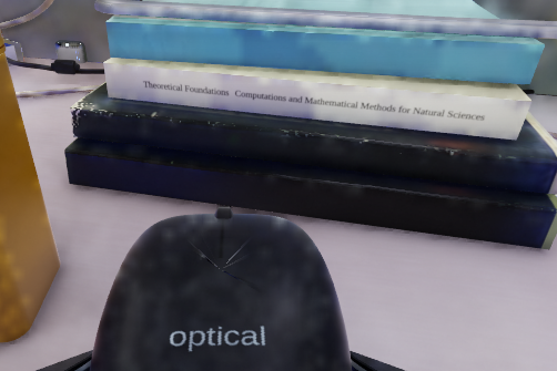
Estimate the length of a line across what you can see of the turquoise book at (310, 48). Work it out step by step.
Physical span ≈ 24.8 cm
Edges: (107, 37), (539, 61)
Span in the image = sqrt((539 - 107)^2 + (61 - 37)^2) = 433 px
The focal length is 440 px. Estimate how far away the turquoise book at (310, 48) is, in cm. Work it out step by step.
Distance = focal length * physical span / span in the image = 440 * 24.8 / 433 = 25.2 cm
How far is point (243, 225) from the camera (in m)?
0.127
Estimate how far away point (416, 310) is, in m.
0.207
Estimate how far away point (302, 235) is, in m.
0.126
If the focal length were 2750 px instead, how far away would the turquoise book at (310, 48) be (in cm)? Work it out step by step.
Distance = focal length * physical span / span in the image = 2750 * 24.8 / 433 = 157.5 cm
